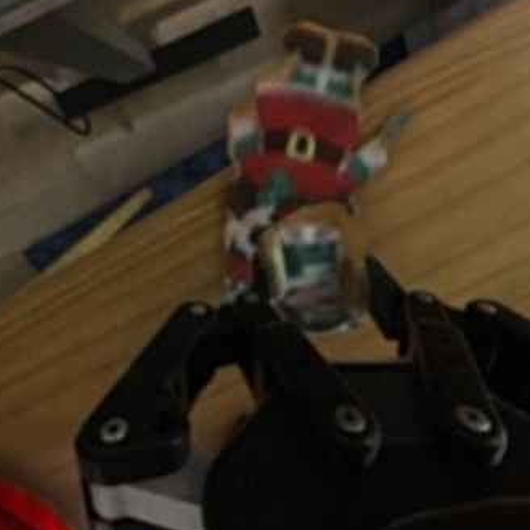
Q1. In the direction the gripper is pointing, how far off is the patterned cutout at (x=309, y=156)? Report lengths in meters. Number only.
A1. 0.030

Q2. What's the image-vertical offset of the patterned cutout at (x=309, y=156) from the gripper's line in the wrist camera? Report lengths in meters.
A2. up: 0.054

